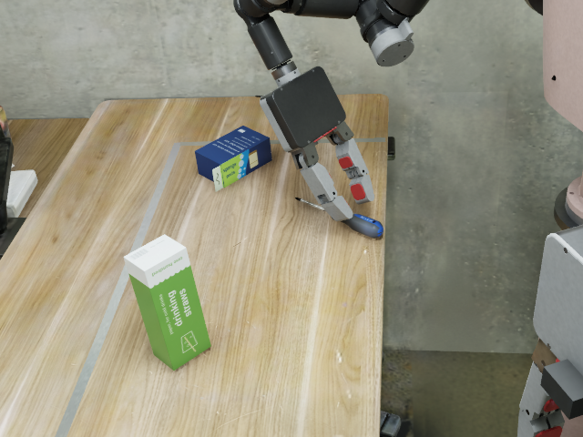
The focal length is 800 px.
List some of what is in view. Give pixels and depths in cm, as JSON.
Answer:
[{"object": "dark blue box", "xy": [223, 168], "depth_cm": 167.0}, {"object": "screwdriver", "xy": [371, 231], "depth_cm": 149.2}]

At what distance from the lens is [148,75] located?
203.2 cm

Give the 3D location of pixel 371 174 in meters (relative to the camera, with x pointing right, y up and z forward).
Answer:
(0.168, 0.093, 1.692)

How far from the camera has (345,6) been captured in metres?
1.44

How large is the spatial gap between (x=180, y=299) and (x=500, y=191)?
1152 millimetres

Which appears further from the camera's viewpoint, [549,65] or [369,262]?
[369,262]

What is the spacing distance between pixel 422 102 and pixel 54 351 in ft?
3.60

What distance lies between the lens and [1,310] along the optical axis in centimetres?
142.4

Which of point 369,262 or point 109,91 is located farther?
point 109,91

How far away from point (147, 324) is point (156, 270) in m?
0.13

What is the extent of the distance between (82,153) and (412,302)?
1.05 m

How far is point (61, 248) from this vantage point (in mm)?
1561

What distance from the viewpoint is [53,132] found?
2070 mm

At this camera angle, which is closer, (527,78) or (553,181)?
(527,78)

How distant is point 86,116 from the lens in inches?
83.64

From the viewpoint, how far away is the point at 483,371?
2.37 metres

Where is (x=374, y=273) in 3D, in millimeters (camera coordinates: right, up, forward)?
(148, -98, 1428)

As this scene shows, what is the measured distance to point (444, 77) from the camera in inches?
76.46
